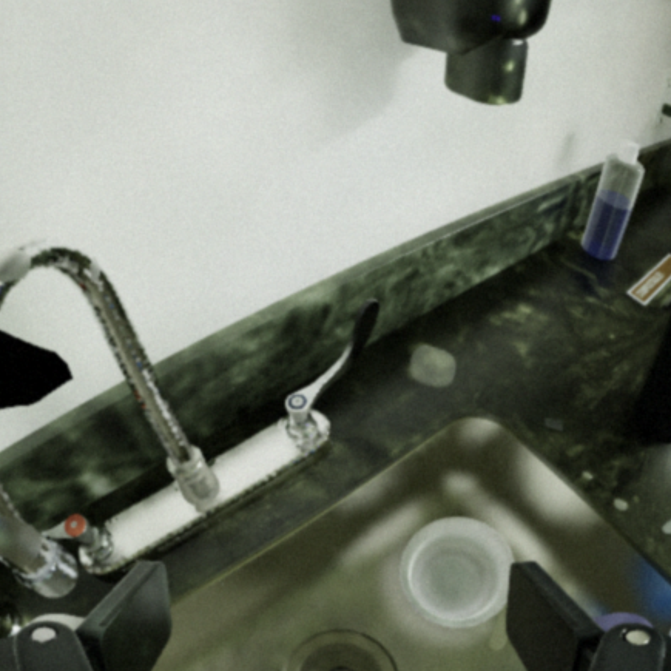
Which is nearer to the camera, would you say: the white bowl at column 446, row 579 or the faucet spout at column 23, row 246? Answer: The faucet spout.
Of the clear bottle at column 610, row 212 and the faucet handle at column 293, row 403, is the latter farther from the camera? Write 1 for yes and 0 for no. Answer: 0
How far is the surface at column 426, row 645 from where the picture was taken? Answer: 16.0 in.
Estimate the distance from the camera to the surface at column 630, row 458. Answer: 15.2 in.
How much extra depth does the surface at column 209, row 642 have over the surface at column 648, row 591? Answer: 2.7 in.
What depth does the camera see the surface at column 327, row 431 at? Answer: 15.9 in.
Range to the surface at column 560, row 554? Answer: 16.7 in.
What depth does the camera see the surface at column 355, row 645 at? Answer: 16.3 in.
